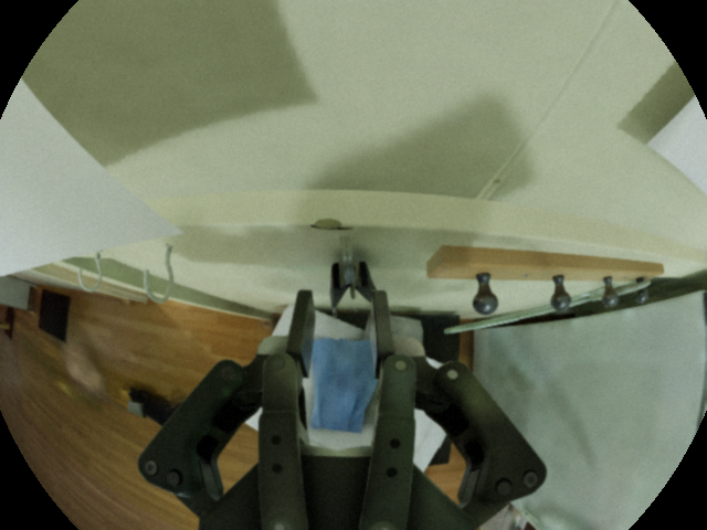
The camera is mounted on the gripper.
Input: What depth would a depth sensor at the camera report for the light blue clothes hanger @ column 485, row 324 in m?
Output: Maybe 0.328 metres.
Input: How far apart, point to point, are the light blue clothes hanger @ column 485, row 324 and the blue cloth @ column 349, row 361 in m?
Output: Estimated: 0.429 metres.
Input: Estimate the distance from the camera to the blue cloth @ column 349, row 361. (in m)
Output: 0.668 metres, roughly.
